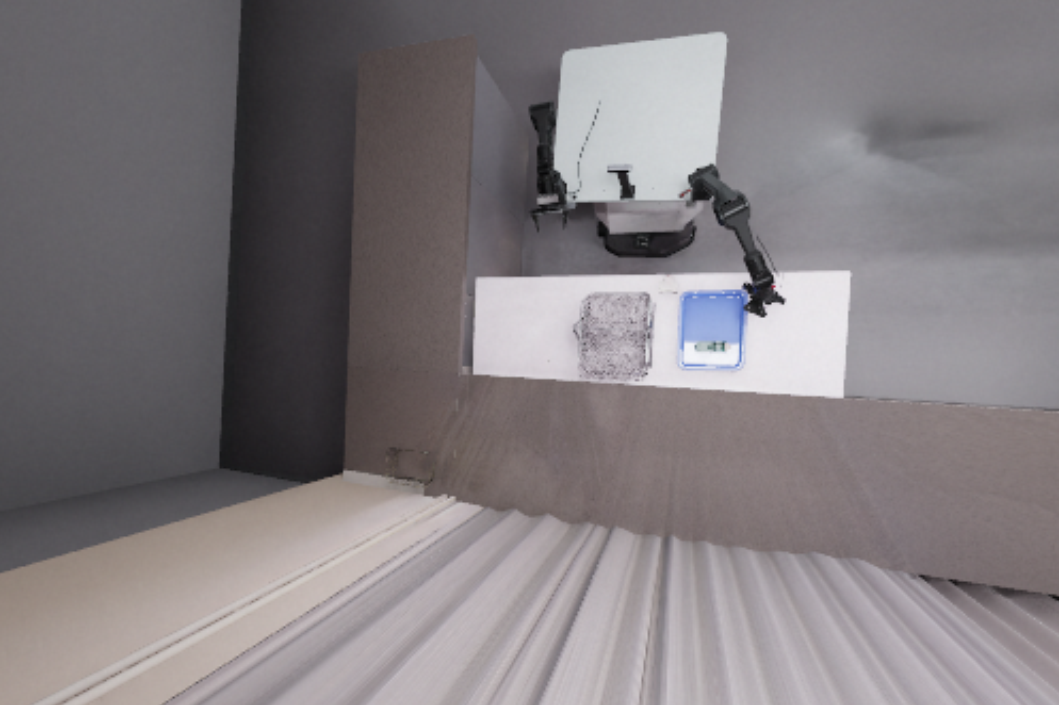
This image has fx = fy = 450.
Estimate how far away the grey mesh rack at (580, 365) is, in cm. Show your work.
Physical span ≈ 30.6 cm
Edge pixels: (577, 336), (653, 336)
Apparent span = 653 − 577 = 76 px
Distance = focal length × physical span / apparent span = 450 × 30.6 / 76 = 181.2 cm
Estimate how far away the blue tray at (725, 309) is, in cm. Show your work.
Physical span ≈ 32.5 cm
Edge pixels: (712, 289), (712, 370)
Apparent span = 370 − 289 = 81 px
Distance = focal length × physical span / apparent span = 450 × 32.5 / 81 = 180.6 cm
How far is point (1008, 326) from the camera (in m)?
2.159
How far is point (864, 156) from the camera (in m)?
2.315
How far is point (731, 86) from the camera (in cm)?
248.5
